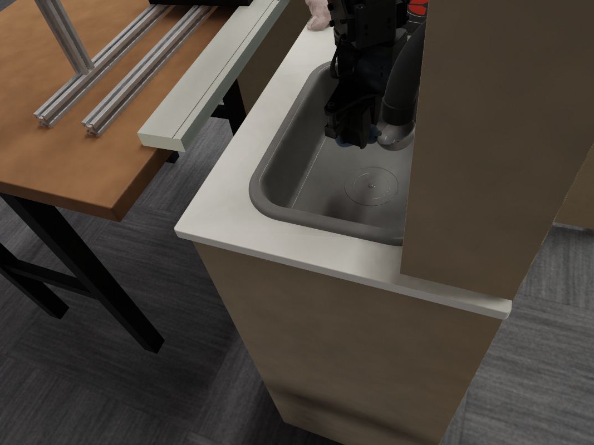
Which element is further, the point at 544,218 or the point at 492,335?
the point at 492,335

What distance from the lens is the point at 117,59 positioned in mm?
671

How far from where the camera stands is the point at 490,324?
34.4 centimetres

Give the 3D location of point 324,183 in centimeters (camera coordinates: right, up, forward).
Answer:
(3.0, 4.2, 48.9)

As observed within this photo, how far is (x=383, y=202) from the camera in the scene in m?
0.463

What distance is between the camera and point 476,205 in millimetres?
256

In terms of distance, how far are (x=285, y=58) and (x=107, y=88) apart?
271mm

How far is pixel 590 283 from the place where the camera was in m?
0.999

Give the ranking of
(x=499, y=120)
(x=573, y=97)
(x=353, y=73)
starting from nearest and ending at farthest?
1. (x=573, y=97)
2. (x=499, y=120)
3. (x=353, y=73)

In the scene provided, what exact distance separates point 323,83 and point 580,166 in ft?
1.129

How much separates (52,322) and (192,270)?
359mm

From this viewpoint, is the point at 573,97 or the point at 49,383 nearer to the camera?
the point at 573,97

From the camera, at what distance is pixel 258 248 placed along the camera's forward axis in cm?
36.7

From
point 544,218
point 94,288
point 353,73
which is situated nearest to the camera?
point 544,218

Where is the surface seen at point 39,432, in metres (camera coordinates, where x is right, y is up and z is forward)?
(-0.538, -0.438, 0.937)

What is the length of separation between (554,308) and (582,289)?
8.3cm

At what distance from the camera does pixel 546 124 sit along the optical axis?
0.203m

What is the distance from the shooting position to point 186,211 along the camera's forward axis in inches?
15.87

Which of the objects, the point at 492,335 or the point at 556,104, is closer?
the point at 556,104

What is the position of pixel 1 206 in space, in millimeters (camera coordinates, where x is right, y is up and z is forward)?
(-912, 51, 1387)

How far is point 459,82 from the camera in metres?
0.202

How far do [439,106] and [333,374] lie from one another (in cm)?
42.2

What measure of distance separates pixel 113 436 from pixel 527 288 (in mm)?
935
